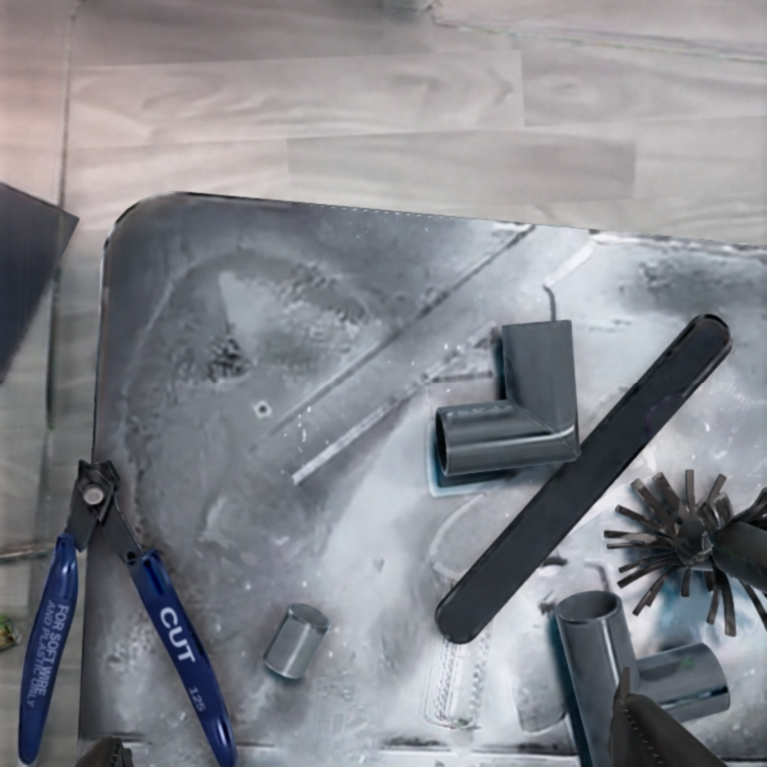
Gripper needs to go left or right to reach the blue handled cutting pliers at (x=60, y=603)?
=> Left
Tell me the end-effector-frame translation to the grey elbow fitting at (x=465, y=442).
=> Right by 3.9cm, down by 4.8cm and forward by 16.7cm
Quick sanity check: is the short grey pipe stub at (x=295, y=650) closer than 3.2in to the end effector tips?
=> No
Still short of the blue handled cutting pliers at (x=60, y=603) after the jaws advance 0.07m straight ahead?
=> Yes
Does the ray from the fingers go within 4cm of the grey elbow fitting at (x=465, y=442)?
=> No
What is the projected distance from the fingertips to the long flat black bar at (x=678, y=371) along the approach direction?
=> 20.2cm
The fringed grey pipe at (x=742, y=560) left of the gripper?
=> No
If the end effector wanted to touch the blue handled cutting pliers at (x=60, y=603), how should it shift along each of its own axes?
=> Left by 12.2cm, down by 11.1cm and forward by 15.5cm
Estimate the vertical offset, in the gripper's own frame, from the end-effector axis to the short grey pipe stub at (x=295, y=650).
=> Down by 12.8cm
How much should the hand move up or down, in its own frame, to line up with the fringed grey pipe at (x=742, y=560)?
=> Down by 7.8cm
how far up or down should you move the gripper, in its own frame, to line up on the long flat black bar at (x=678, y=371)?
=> Down by 3.4cm
